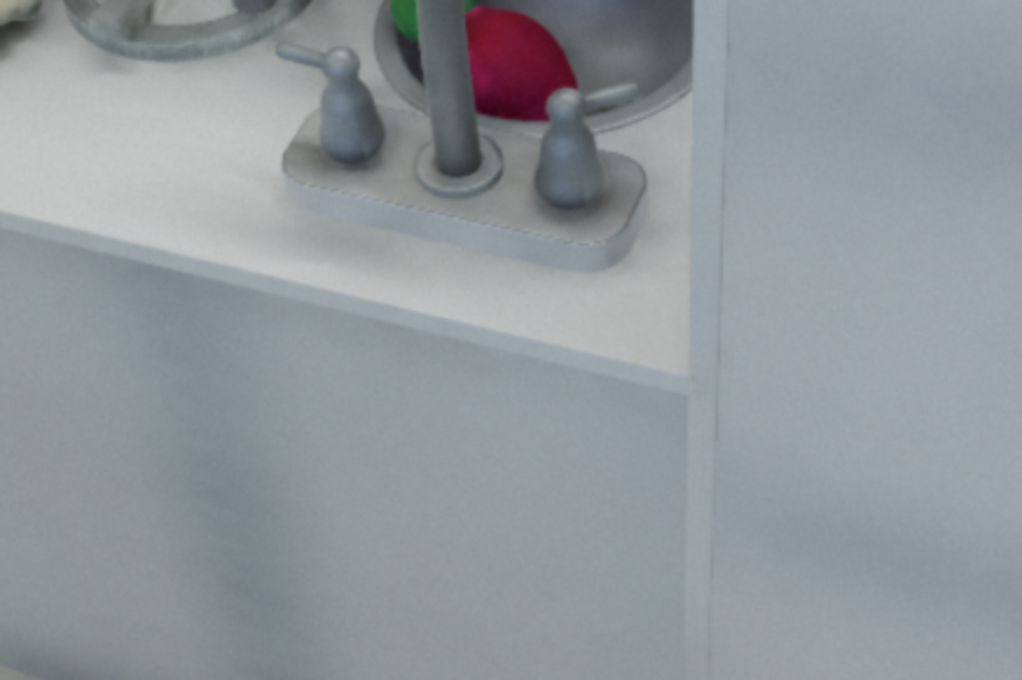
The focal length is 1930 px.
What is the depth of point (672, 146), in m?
0.838
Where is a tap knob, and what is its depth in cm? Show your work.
Position in the image: (361, 122)
Endpoints: (314, 49), (367, 160)
Span in pixels = √((367 − 314)² + (160 − 49)²) = 123 px
Actual span ≈ 5.3 cm
Depth = focal length × actual span / span in pixels = 1930 × 5.3 / 123 = 83.2 cm
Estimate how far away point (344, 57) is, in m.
0.800
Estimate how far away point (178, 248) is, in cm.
83.2
